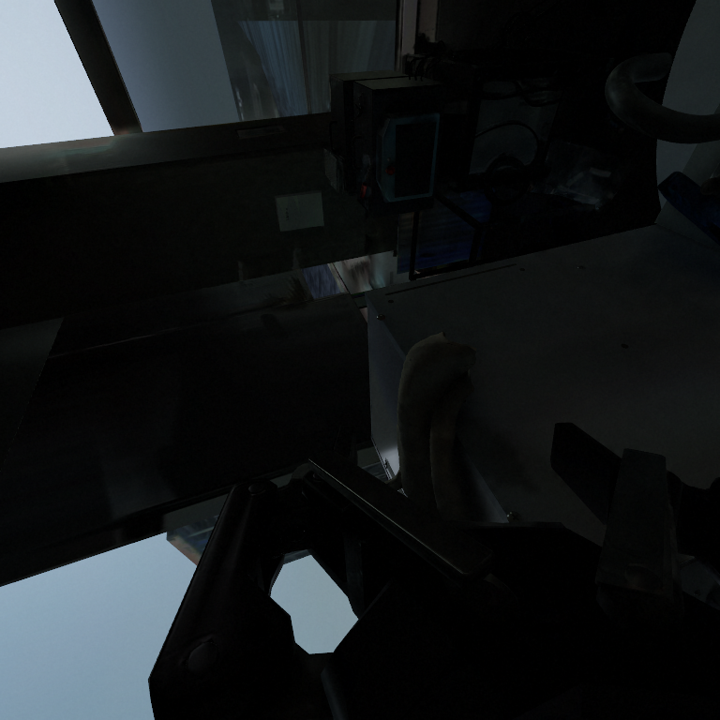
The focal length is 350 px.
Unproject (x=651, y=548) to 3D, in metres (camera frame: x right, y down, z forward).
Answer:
(0.055, 0.036, 0.067)

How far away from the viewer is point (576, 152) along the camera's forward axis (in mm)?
1581

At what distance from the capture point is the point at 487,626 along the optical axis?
59 mm

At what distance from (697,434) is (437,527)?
252 mm

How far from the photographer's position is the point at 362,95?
1.337 meters

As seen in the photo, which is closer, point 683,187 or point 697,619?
point 697,619

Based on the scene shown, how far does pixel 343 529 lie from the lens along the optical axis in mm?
91

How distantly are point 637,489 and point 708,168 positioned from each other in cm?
47.3

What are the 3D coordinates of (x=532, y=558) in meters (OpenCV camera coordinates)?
(0.039, 0.045, 0.080)

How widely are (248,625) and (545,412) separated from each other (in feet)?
0.751

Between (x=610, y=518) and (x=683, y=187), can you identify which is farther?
(x=683, y=187)

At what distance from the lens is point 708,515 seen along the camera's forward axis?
97 mm

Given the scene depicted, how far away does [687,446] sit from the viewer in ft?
0.714

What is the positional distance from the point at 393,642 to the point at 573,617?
3.4cm

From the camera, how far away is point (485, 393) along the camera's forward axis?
25.4 centimetres

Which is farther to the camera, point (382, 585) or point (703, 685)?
point (382, 585)

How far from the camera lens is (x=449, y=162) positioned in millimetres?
1556
